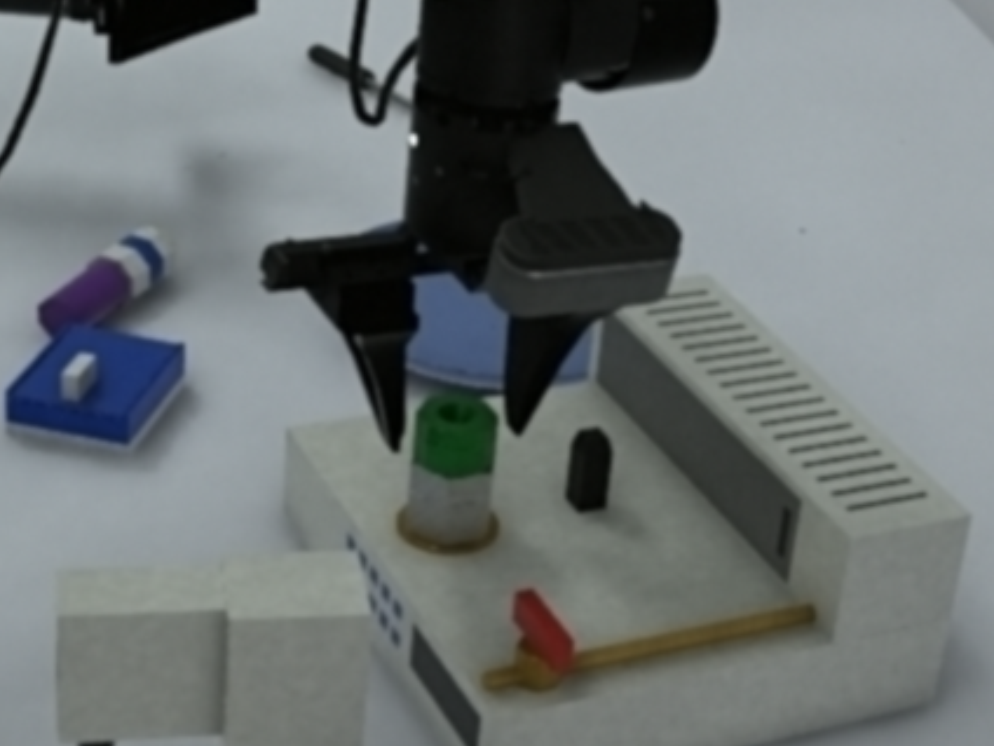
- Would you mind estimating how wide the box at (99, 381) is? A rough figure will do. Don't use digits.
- seven centimetres
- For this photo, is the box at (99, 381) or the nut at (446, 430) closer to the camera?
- the nut
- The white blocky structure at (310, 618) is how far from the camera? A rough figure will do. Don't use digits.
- seventy-nine centimetres
